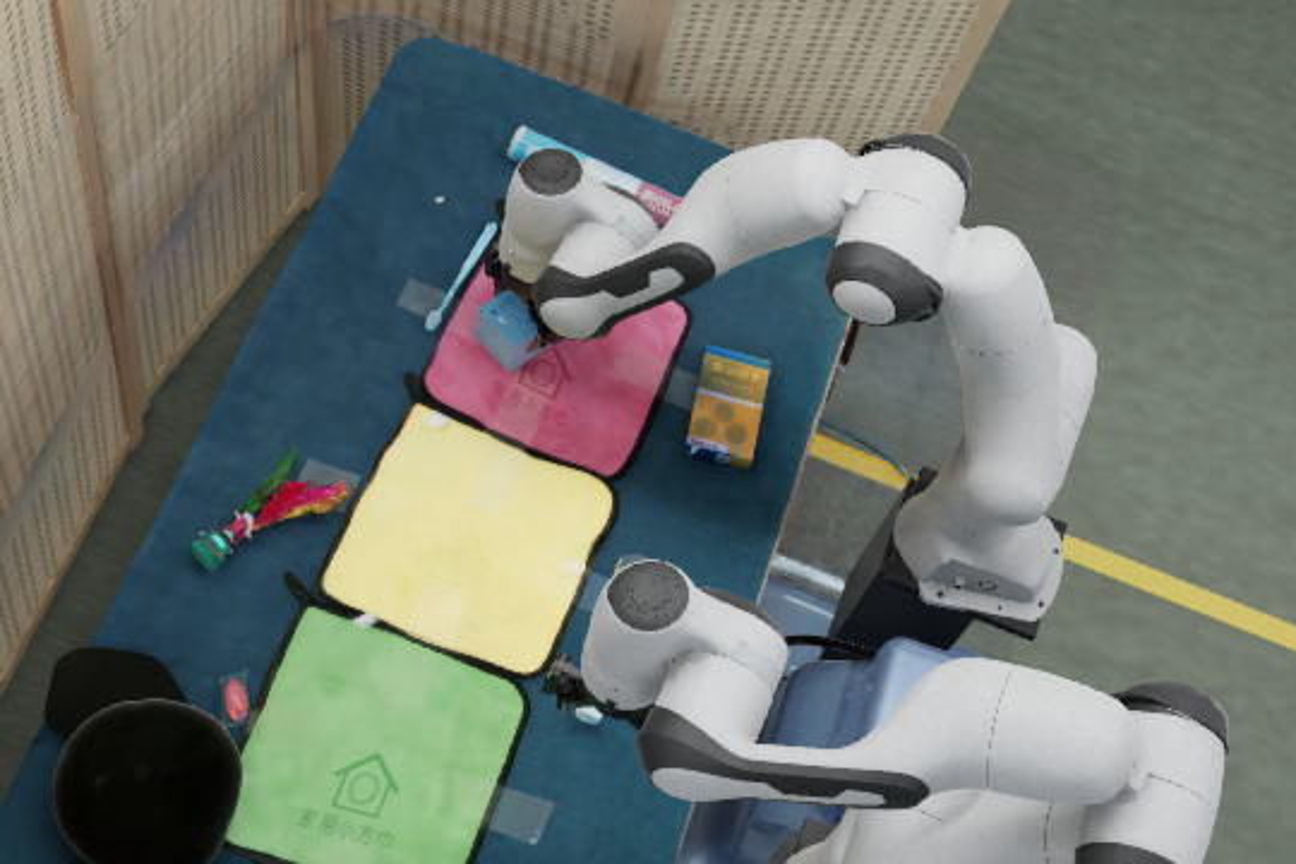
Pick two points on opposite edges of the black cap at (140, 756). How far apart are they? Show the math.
Actual span ≈ 18.2 cm
Opposite edges: (62, 756), (239, 756)
Apparent span = 239 − 62 = 177 px
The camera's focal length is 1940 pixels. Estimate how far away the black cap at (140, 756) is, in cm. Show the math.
Depth = focal length × actual span / apparent span = 1940 × 18.2 / 177 = 199.5 cm
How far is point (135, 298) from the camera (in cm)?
284.2
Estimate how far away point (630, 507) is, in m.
2.418
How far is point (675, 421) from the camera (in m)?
2.486
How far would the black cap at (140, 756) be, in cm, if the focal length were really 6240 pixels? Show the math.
Depth = focal length × actual span / apparent span = 6240 × 18.2 / 177 = 641.6 cm
